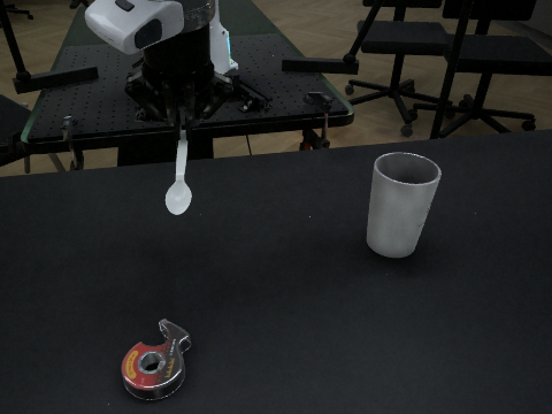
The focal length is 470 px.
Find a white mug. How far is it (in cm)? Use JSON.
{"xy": [396, 209], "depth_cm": 61.3}
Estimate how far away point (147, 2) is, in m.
0.44
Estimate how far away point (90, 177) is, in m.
0.85
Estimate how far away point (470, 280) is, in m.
0.63
